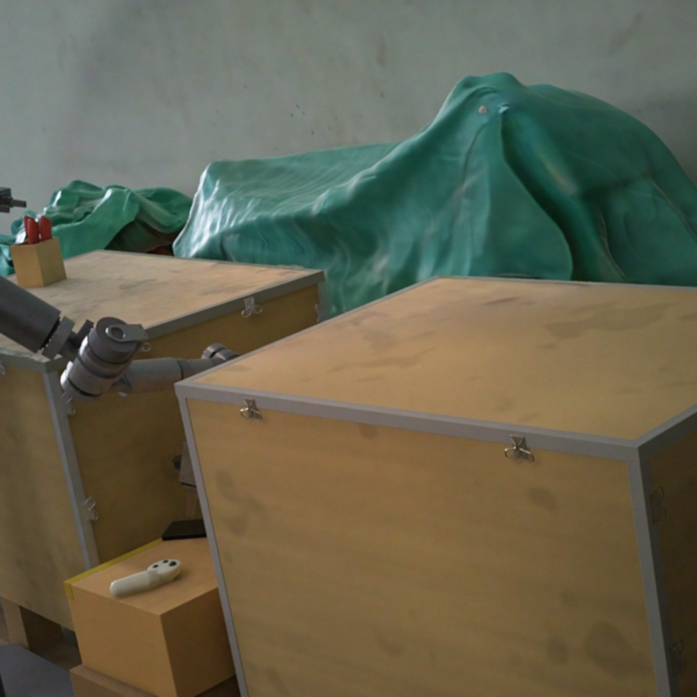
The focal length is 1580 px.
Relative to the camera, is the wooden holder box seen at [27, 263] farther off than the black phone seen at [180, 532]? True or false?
true
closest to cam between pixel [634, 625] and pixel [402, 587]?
Pixel [634, 625] is closer to the camera.
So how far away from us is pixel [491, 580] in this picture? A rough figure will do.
2.2 meters, roughly.
